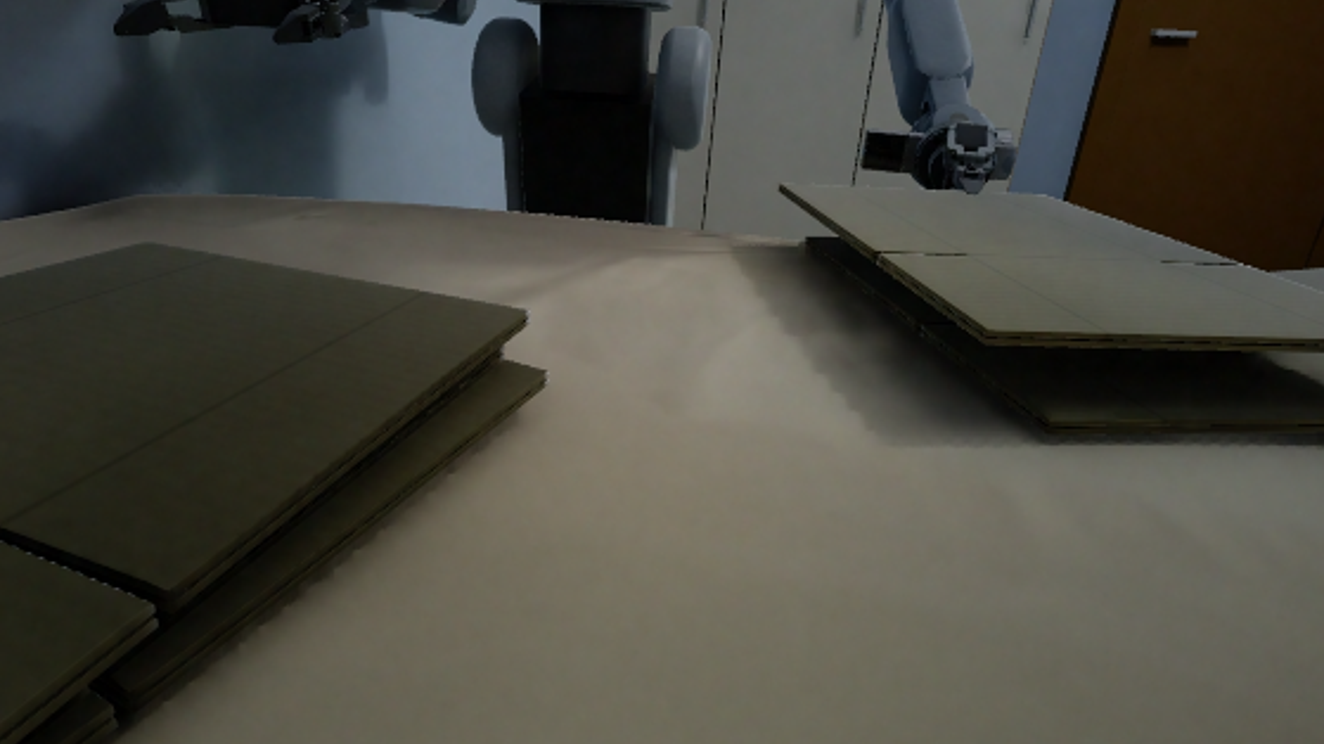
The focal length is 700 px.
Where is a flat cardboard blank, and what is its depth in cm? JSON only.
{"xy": [375, 484], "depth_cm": 21.2}
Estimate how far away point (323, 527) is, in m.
0.193
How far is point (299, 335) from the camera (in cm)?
25.6
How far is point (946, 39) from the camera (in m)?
0.818
